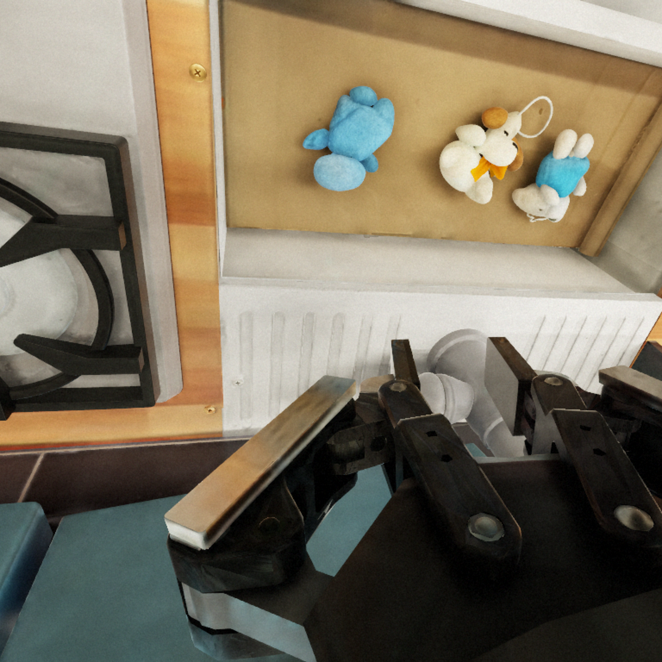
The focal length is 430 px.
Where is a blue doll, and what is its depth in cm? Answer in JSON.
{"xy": [362, 134], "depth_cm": 27.3}
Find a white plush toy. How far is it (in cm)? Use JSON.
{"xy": [504, 127], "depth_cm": 29.6}
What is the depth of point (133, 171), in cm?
18.3
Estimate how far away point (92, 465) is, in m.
0.263
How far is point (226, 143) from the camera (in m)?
0.277
